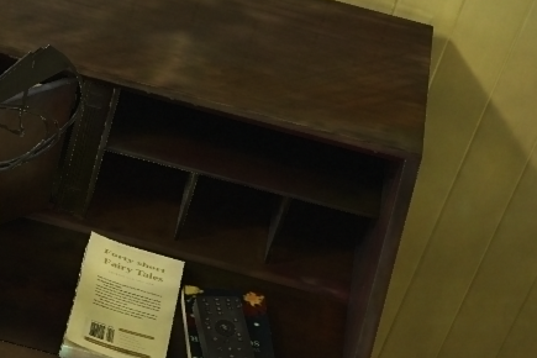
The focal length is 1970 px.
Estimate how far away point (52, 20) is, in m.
2.45
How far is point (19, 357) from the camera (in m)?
2.40
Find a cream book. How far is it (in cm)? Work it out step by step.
Position in the image: (116, 291)
Edge pixels: (75, 294), (172, 319)
Apparent span = sqrt((172 - 75)^2 + (319 - 294)^2) = 100 px
Actual span ≈ 12.6 cm
Depth = focal length * actual span / apparent span = 1970 * 12.6 / 100 = 248.2 cm
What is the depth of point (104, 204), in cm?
260.2
